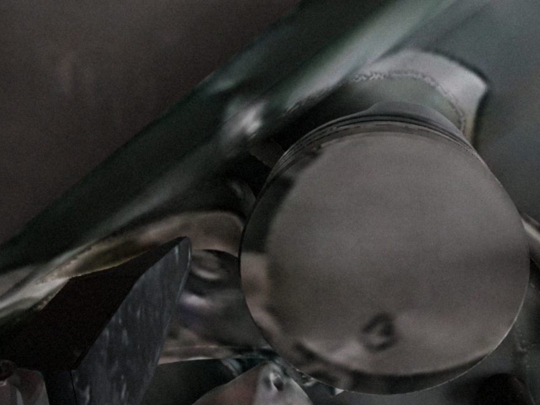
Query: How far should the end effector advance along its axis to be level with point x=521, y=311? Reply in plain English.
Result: The forward distance from the fingertips along the approach axis to point x=521, y=311 is 5.0 cm.
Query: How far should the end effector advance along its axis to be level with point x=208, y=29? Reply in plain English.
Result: The forward distance from the fingertips along the approach axis to point x=208, y=29 is 6.3 cm.
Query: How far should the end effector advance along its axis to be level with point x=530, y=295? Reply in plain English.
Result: The forward distance from the fingertips along the approach axis to point x=530, y=295 is 5.0 cm.
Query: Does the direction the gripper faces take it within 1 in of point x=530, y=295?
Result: no
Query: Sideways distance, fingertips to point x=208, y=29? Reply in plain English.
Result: Centering the tool tip on point x=208, y=29 calls for a sideways translation of 4.9 cm left.
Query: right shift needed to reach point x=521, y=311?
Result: yes
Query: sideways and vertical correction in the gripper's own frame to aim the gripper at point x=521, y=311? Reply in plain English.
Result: To center point x=521, y=311 on the tool axis, the gripper moves 6.0 cm right and 5.0 cm down.
